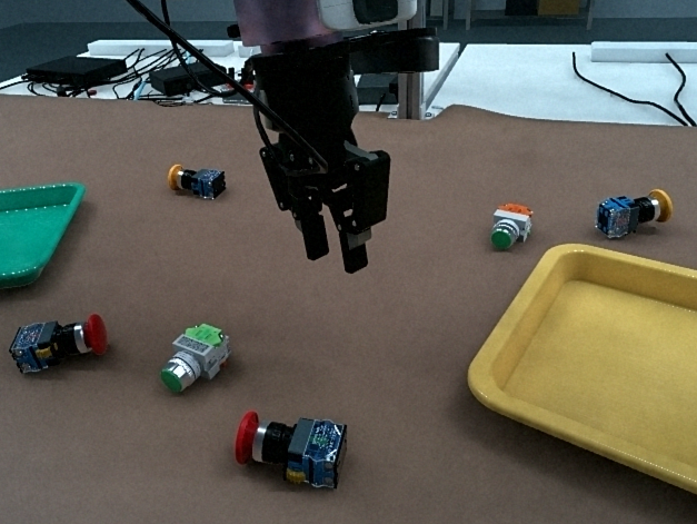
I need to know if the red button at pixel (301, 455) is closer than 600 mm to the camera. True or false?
True
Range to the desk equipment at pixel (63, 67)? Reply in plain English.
The depth is 1490 mm.
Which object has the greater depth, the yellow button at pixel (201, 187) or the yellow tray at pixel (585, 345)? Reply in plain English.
I think the yellow button.
